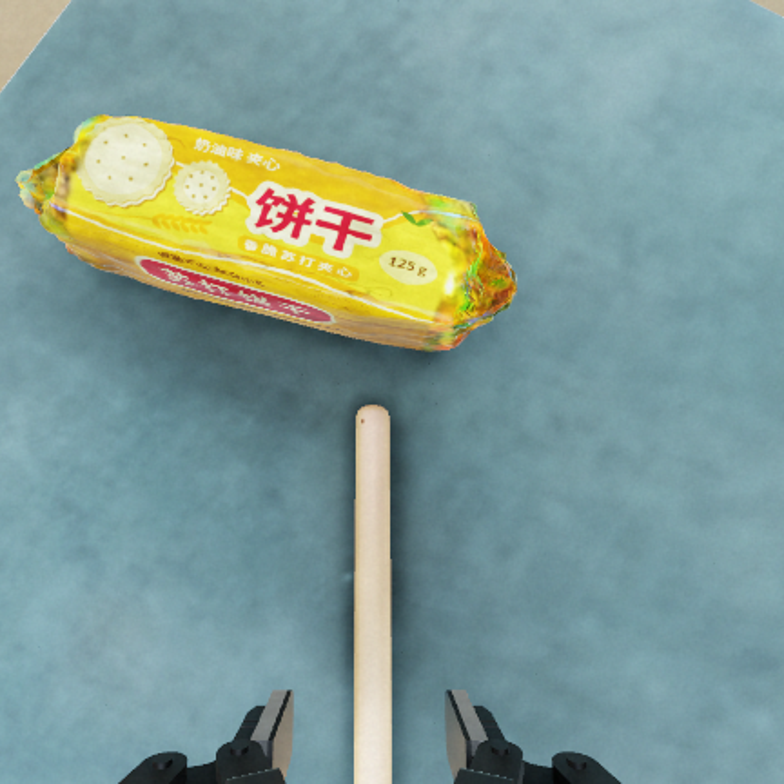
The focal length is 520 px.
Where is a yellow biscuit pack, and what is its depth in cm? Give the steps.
Position in the image: (102, 200)
Opposite edges: (23, 170), (515, 292)
Size in pixels = √((515 - 23)² + (292 - 170)²) = 507 px
Actual size ≈ 20.4 cm
Distance from the camera = focal length × actual size / size in pixels = 520 × 20.4 / 507 = 20.9 cm
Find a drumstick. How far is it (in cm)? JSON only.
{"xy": [378, 717], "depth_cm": 20.6}
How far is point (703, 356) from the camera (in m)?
0.244
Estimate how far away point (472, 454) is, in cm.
23.7
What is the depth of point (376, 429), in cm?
22.3
